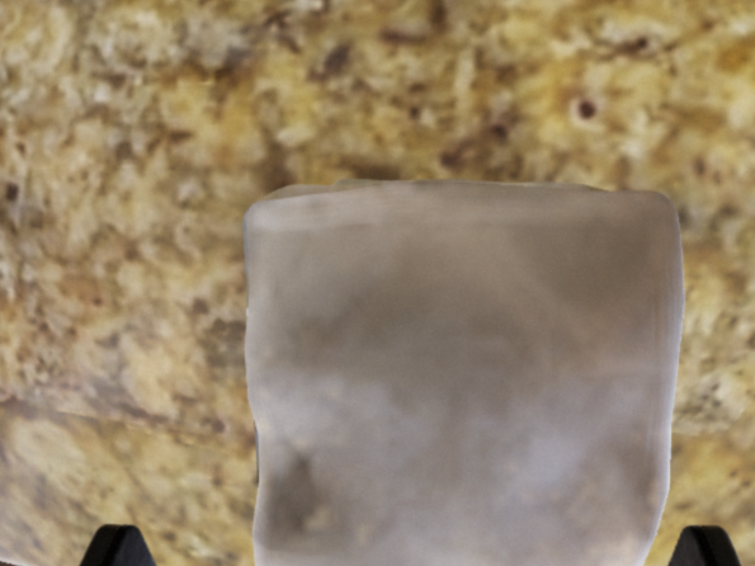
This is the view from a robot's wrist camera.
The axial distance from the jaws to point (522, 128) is 12.6 cm.
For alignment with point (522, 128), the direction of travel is right.
